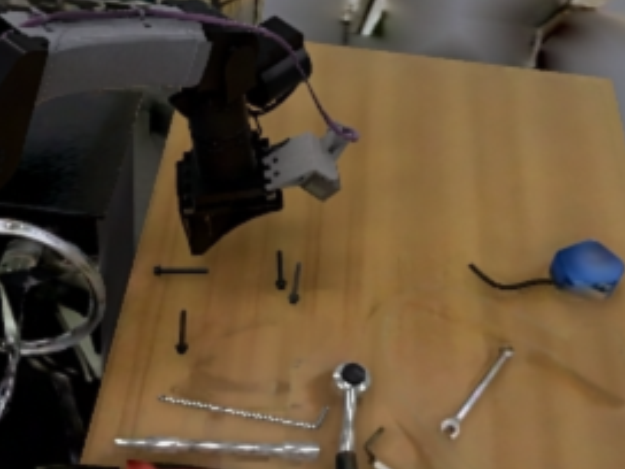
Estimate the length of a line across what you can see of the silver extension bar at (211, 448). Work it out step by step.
True span: about 18.1 cm
Edge pixels: (115, 445), (319, 452)
Span in the image = sqrt((319 - 115)^2 + (452 - 445)^2) = 204 px
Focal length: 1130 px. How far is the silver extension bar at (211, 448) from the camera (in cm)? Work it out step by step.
Depth = focal length * true span / span in the image = 1130 * 18.1 / 204 = 100.3 cm
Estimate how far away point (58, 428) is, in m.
1.368
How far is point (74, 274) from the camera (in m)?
1.206
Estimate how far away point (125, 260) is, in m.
1.389
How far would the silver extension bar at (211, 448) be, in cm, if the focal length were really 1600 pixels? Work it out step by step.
Depth = focal length * true span / span in the image = 1600 * 18.1 / 204 = 142.0 cm
